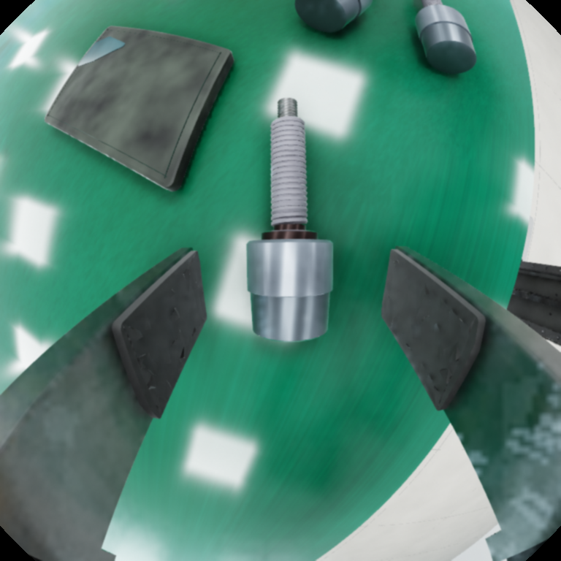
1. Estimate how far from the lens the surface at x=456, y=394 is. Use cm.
4.0 centimeters
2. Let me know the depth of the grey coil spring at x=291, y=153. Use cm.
8.5 centimeters
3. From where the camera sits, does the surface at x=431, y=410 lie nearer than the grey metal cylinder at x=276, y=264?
Nope
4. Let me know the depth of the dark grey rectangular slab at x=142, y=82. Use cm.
9.0 centimeters
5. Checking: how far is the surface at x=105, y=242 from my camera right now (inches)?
4.4 inches
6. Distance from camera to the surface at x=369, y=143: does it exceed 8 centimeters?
Yep
